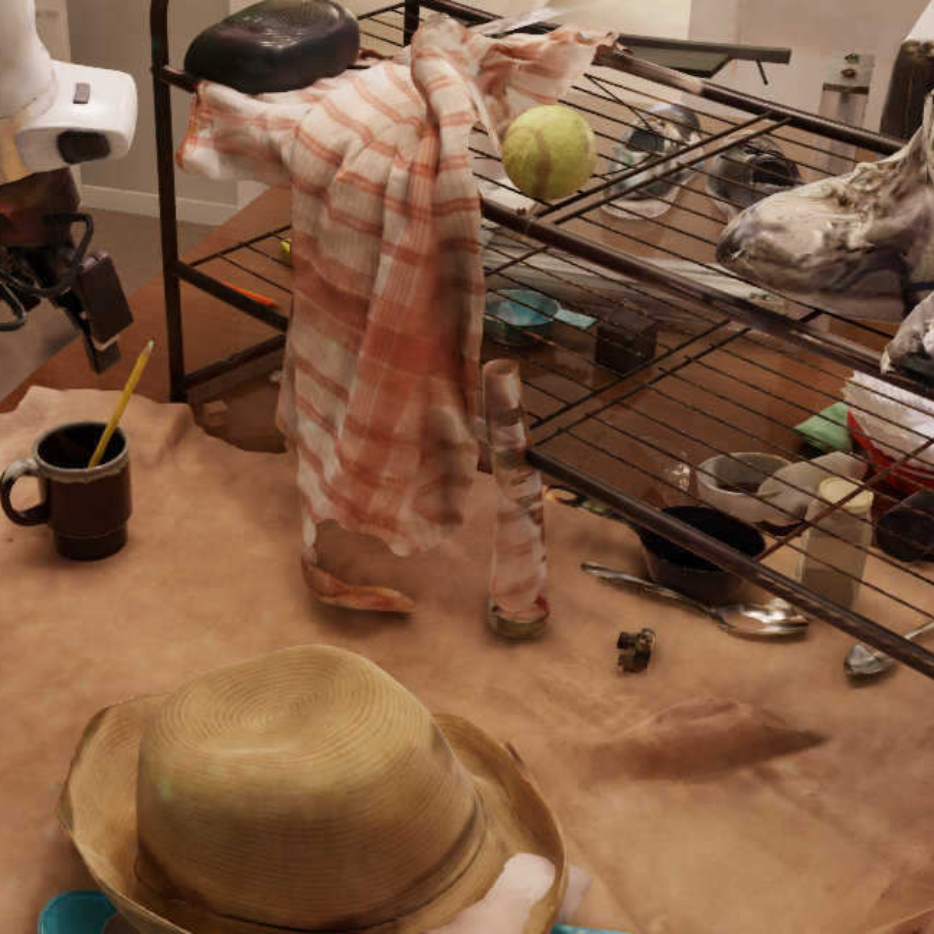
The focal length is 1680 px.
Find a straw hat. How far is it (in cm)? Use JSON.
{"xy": [203, 839], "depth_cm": 92.8}
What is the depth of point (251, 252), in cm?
179.1
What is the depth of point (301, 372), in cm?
126.5
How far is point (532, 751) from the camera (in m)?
1.10
